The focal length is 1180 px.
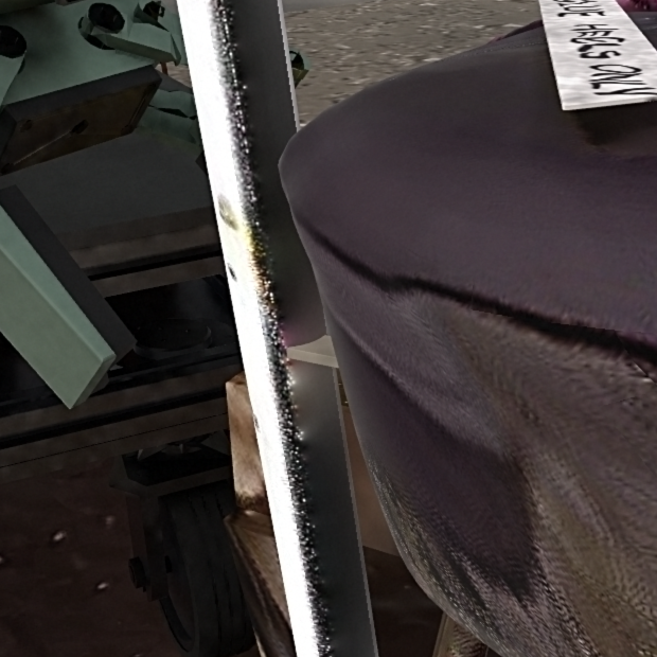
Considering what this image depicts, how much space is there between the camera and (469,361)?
0.575 ft

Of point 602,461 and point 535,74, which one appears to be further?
point 535,74

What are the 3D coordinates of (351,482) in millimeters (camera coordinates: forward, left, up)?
(307, -6, -40)

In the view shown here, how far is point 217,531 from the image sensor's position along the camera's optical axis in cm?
76.4

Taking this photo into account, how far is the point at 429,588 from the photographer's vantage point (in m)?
0.228

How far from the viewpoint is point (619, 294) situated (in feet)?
0.542

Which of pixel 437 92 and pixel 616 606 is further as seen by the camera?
pixel 437 92

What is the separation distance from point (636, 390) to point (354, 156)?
0.242ft

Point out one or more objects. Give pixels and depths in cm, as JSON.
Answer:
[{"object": "white pole", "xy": [330, 573], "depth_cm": 30.7}]

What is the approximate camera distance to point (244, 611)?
0.772 metres

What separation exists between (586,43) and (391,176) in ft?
0.176

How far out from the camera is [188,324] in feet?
2.527

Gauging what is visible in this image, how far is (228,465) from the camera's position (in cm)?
77.3

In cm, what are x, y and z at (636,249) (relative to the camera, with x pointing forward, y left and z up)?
(16.8, -4.3, 1.1)

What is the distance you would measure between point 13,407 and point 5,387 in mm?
98

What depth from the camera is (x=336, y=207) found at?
0.670 ft

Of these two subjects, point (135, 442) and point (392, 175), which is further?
point (135, 442)

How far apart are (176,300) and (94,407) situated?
21.4 cm
